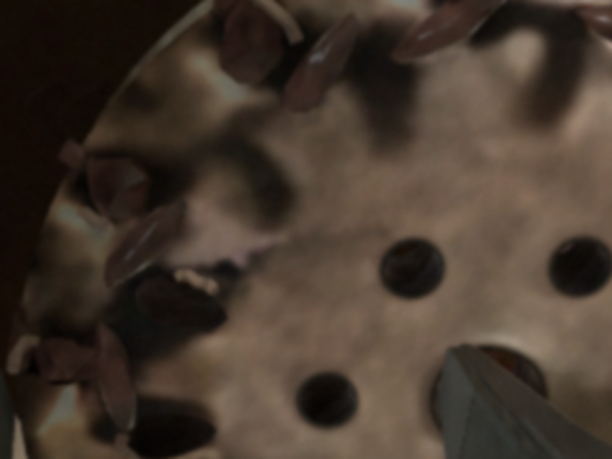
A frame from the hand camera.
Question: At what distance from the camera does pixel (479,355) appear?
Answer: Pixel (479,355) sits about 140 mm away.

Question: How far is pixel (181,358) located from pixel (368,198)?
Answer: Straight line: 30 mm.

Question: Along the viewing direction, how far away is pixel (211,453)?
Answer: I'd estimate 155 mm.

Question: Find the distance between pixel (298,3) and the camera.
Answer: The camera is 138 mm from pixel (298,3).

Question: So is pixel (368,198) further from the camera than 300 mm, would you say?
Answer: No.

